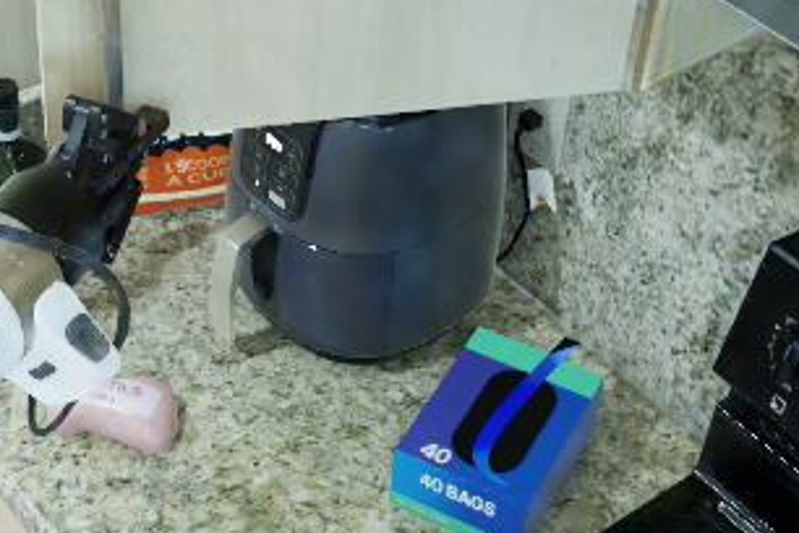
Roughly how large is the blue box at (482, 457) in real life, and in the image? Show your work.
Physical size ≈ 20.6 cm
Opposite edges: (442, 527), (545, 352)
Size in pixels = √((545 − 442)² + (527 − 352)²) = 203 px
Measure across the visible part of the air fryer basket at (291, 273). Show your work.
Physical size ≈ 17.8 cm
Opposite edges: (216, 247), (394, 271)
Size in pixels = √((394 − 216)² + (271 − 247)²) = 180 px
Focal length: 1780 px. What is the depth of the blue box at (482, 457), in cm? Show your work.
Distance from the camera = focal length × physical size / size in pixels = 1780 × 20.6 / 203 = 180.6 cm
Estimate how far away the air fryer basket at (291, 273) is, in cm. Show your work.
Distance from the camera = focal length × physical size / size in pixels = 1780 × 17.8 / 180 = 176.0 cm
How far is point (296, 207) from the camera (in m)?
1.740
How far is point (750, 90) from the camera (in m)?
1.552
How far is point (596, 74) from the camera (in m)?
1.240
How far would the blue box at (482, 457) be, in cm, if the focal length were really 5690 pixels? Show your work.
Distance from the camera = focal length × physical size / size in pixels = 5690 × 20.6 / 203 = 577.4 cm
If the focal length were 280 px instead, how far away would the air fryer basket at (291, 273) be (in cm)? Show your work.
Distance from the camera = focal length × physical size / size in pixels = 280 × 17.8 / 180 = 27.7 cm
